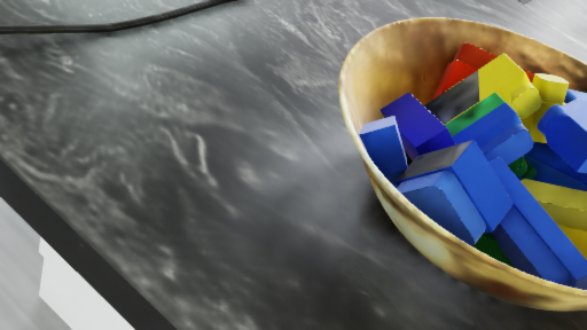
* **the black cable @ (117, 24) distance from lens (cm):** 93.2
* **sensor-to-pixel (30, 182) distance (cm):** 75.4
* **pixel (571, 34) to pixel (312, 56) depth separation (cm):** 19.2
* **front-most of pixel (208, 269), pixel (137, 32):** pixel (208, 269)
* **distance between pixel (312, 56) and pixel (436, 32) (cm):** 13.6
